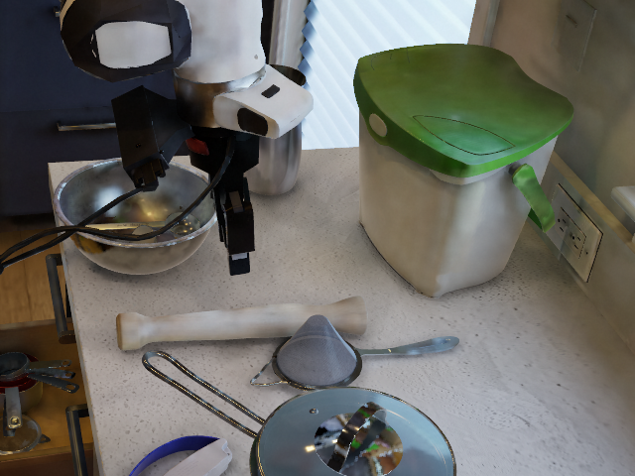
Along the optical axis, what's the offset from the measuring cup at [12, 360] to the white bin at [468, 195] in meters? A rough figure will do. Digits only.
-0.3
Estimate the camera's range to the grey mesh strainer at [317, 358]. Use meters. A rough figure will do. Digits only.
1.1
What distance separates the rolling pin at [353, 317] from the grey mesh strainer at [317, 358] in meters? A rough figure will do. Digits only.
0.1
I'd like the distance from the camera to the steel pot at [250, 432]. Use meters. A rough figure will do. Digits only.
0.9
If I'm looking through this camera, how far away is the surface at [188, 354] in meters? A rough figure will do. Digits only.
1.1
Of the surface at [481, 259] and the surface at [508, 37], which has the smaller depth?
surface at [481, 259]
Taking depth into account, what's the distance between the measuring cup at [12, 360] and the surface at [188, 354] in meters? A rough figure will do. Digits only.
0.5
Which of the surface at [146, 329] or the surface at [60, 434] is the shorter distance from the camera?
surface at [146, 329]
